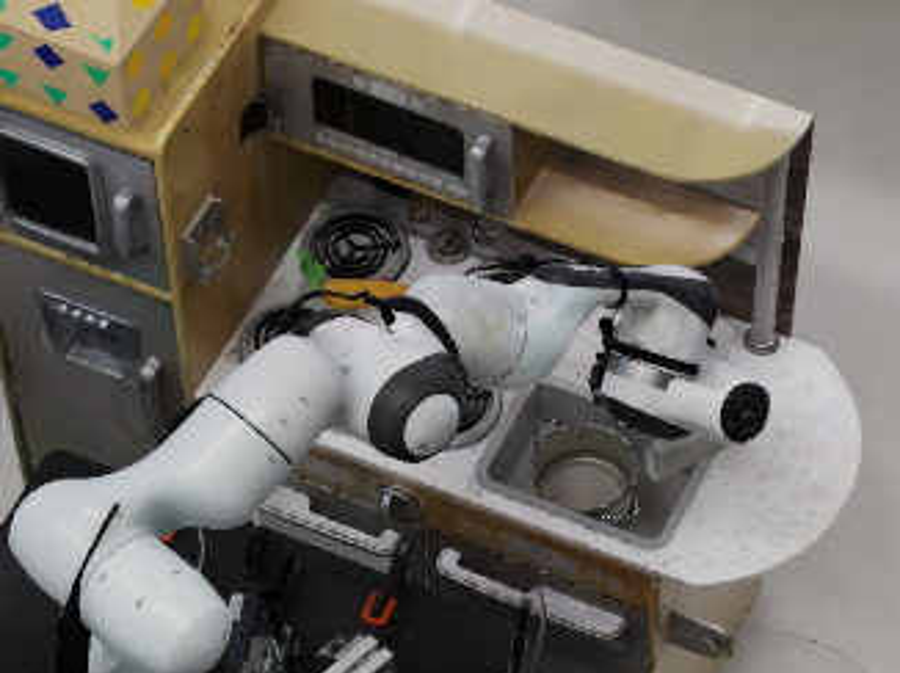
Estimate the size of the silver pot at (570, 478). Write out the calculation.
Physical span ≈ 13.2 cm
Edges: (530, 462), (637, 479)
Span in pixels = √((637 - 530)² + (479 - 462)²) = 108 px
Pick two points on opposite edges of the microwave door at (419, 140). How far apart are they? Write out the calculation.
Physical span ≈ 30.9 cm
Edges: (271, 88), (513, 174)
Span in pixels = √((513 - 271)² + (174 - 88)²) = 257 px
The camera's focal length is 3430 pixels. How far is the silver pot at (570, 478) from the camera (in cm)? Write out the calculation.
Depth = focal length · physical span / span in pixels = 3430 · 13.2 / 108 = 419.2 cm
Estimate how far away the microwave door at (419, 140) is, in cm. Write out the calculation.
Depth = focal length · physical span / span in pixels = 3430 · 30.9 / 257 = 412.4 cm
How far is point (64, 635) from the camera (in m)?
3.32
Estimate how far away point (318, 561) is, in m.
3.84
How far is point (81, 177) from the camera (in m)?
3.87
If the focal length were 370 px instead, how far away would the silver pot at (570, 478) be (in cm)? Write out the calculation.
Depth = focal length · physical span / span in pixels = 370 · 13.2 / 108 = 45.2 cm
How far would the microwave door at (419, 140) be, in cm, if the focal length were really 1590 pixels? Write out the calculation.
Depth = focal length · physical span / span in pixels = 1590 · 30.9 / 257 = 191.2 cm
